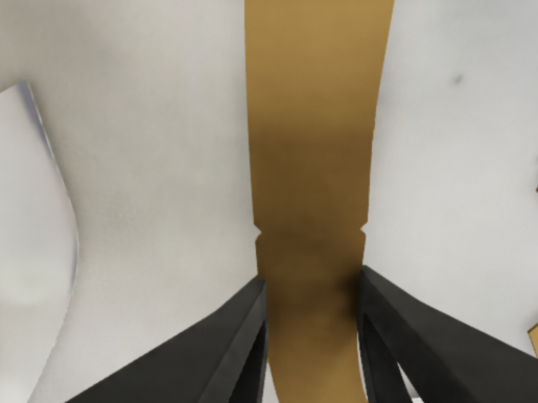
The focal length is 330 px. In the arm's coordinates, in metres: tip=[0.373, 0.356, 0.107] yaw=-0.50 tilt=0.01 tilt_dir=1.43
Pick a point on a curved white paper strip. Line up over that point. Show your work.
Curved white paper strip: pixel (9, 155)
Spot straight below the gripper: (310, 243)
Gap right in the image ≈ -0.104 m
Gap up in the image ≈ 0.034 m
Image right, in the arm's axes = (cos(yaw), sin(yaw)) = (cos(-0.50), sin(-0.50)) = (0.878, -0.479)
Image up, in the arm's axes = (-sin(yaw), cos(yaw)) = (0.479, 0.878)
Move = gap right × image right + gap up × image up = -0.104 × (0.878, -0.479) + 0.034 × (0.479, 0.878) = (-0.075, 0.080) m
Goal = tip + move = (0.373, 0.356) + (-0.075, 0.080) = (0.298, 0.436) m
Distance to move = √((-0.075)² + 0.080²) = 0.110 m
Lined up already (within 0.02 m)? 0.110 ≥ 0.02, so no
